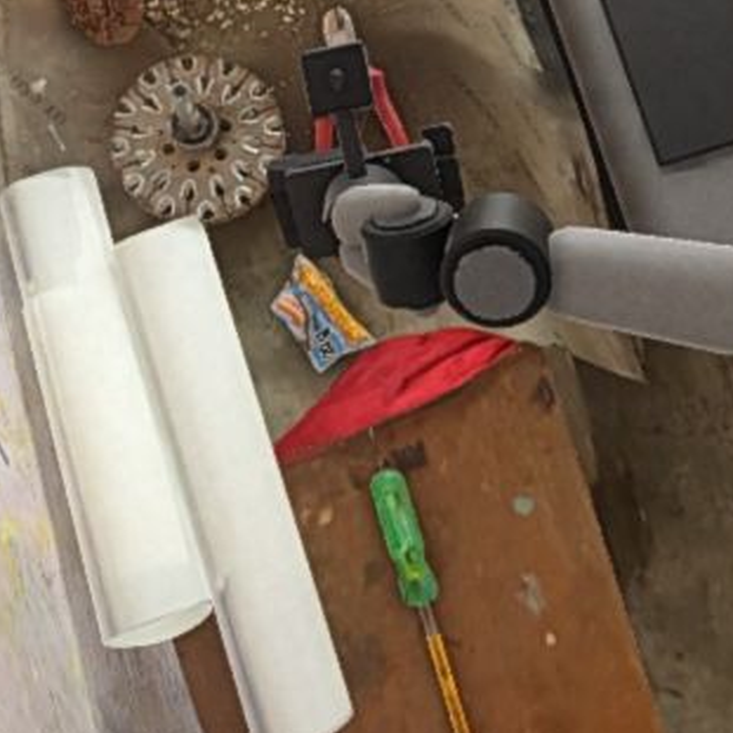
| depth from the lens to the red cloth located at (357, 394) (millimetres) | 1014 |
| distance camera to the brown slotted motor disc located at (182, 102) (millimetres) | 903 |
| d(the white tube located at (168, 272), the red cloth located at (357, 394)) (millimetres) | 180 |
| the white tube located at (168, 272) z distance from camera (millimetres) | 953 |
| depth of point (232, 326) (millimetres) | 978 |
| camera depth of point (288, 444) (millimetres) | 1009 |
